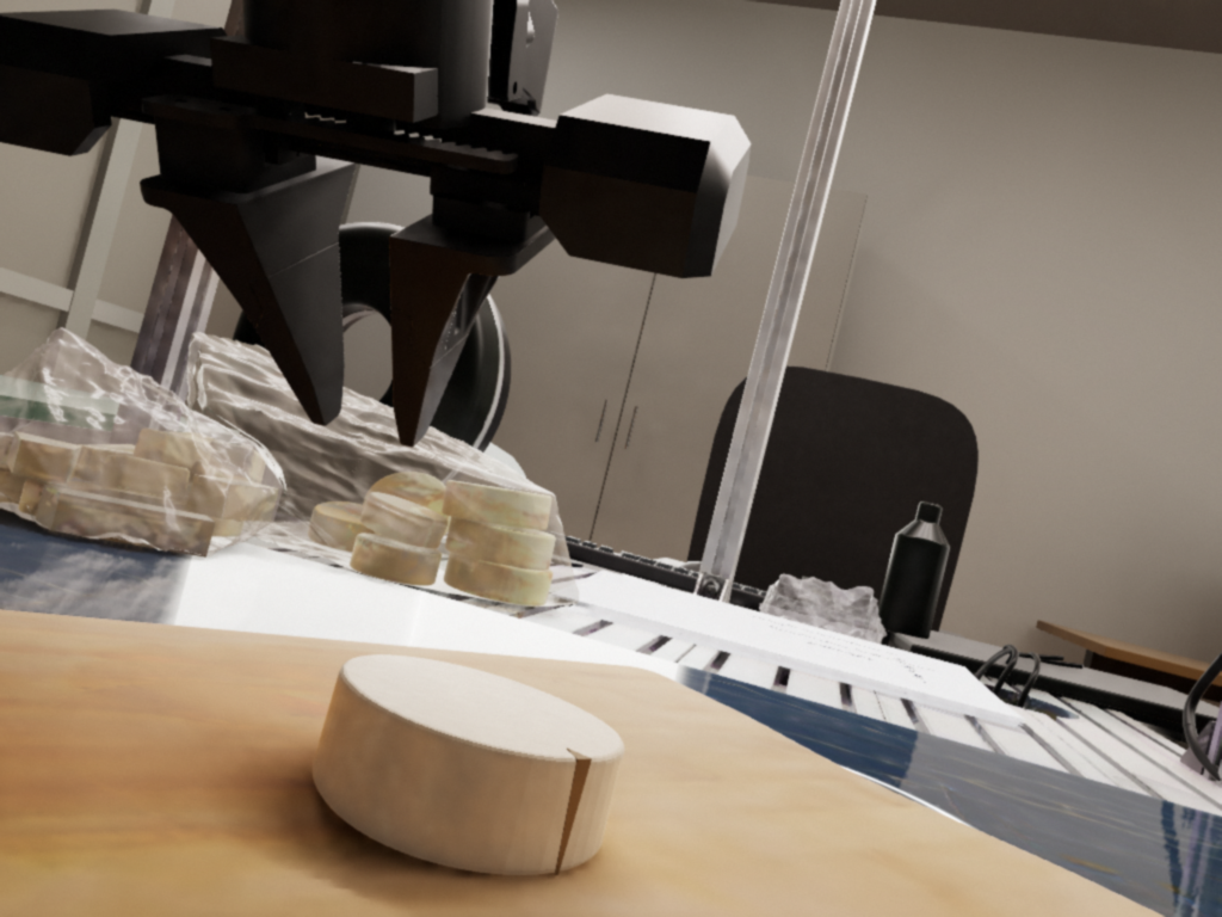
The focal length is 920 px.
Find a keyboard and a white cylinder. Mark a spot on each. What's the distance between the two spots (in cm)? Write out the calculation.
Keyboard: at (574, 547), depth ≈ 95.6 cm
White cylinder: at (482, 807), depth ≈ 15.6 cm
Offset in the image plane ≈ 3.7 cm
Depth offset = 95.6 - 15.6 = 80.0 cm
Total distance = √(offset in the image plane² + depth offset²) = √(3.7² + 80.0²) = 80.1 cm
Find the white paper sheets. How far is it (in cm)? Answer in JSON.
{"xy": [792, 642], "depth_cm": 69.8}
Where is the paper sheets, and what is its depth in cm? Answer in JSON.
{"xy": [586, 609], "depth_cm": 64.0}
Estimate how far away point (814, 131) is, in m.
0.878
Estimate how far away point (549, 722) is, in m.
0.185
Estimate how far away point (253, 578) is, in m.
0.459
